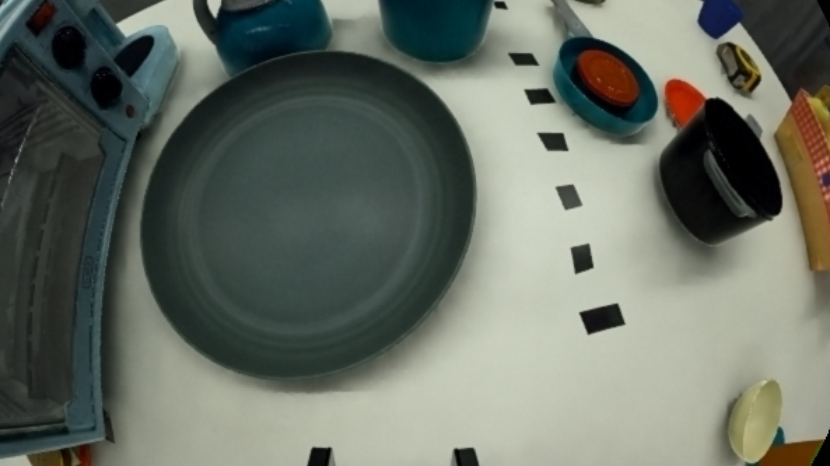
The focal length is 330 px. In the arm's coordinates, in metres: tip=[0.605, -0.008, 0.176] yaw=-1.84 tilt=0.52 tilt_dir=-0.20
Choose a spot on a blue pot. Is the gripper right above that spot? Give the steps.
Blue pot: pixel (445, 18)
Spot straight below the gripper: (399, 402)
Offset right in the image ≈ 0.043 m
Offset up in the image ≈ 0.278 m
Image right, in the arm's axes = (cos(yaw), sin(yaw)) = (cos(-1.84), sin(-1.84)) = (-0.266, -0.964)
Image up, in the arm's axes = (-sin(yaw), cos(yaw)) = (0.964, -0.266)
Move = offset right · image right + offset up · image up = 0.043 · (-0.266, -0.964) + 0.278 · (0.964, -0.266) = (0.257, -0.115) m
Target = tip + move = (0.605, -0.008) + (0.257, -0.115) = (0.862, -0.123) m
Distance to move = √(0.257² + (-0.115)²) = 0.282 m
Lined up (within 0.02 m)? 0.282 ≥ 0.02, so no
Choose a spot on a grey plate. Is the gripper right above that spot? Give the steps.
Grey plate: pixel (290, 237)
Spot straight below the gripper: (399, 402)
Offset right in the image ≈ -0.076 m
Offset up in the image ≈ 0.113 m
Image right, in the arm's axes = (cos(yaw), sin(yaw)) = (cos(-1.84), sin(-1.84)) = (-0.266, -0.964)
Image up, in the arm's axes = (-sin(yaw), cos(yaw)) = (0.964, -0.266)
Move = offset right · image right + offset up · image up = -0.076 · (-0.266, -0.964) + 0.113 · (0.964, -0.266) = (0.129, 0.043) m
Target = tip + move = (0.605, -0.008) + (0.129, 0.043) = (0.734, 0.035) m
Distance to move = √(0.129² + 0.043²) = 0.136 m
Lined up (within 0.02 m)? 0.136 ≥ 0.02, so no
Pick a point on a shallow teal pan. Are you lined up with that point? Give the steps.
Shallow teal pan: pixel (580, 45)
Spot straight below the gripper: (399, 402)
Offset right in the image ≈ 0.194 m
Offset up in the image ≈ 0.312 m
Image right, in the arm's axes = (cos(yaw), sin(yaw)) = (cos(-1.84), sin(-1.84)) = (-0.266, -0.964)
Image up, in the arm's axes = (-sin(yaw), cos(yaw)) = (0.964, -0.266)
Move = offset right · image right + offset up · image up = 0.194 · (-0.266, -0.964) + 0.312 · (0.964, -0.266) = (0.249, -0.270) m
Target = tip + move = (0.605, -0.008) + (0.249, -0.270) = (0.854, -0.278) m
Distance to move = √(0.249² + (-0.270)²) = 0.367 m
Lined up (within 0.02 m)? 0.367 ≥ 0.02, so no
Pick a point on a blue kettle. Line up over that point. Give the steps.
Blue kettle: pixel (308, 24)
Spot straight below the gripper: (399, 402)
Offset right in the image ≈ -0.076 m
Offset up in the image ≈ 0.301 m
Image right, in the arm's axes = (cos(yaw), sin(yaw)) = (cos(-1.84), sin(-1.84)) = (-0.266, -0.964)
Image up, in the arm's axes = (-sin(yaw), cos(yaw)) = (0.964, -0.266)
Move = offset right · image right + offset up · image up = -0.076 · (-0.266, -0.964) + 0.301 · (0.964, -0.266) = (0.310, -0.007) m
Target = tip + move = (0.605, -0.008) + (0.310, -0.007) = (0.915, -0.015) m
Distance to move = √(0.310² + (-0.007)²) = 0.310 m
Lined up to begin with (within 0.02 m)? 0.310 ≥ 0.02, so no
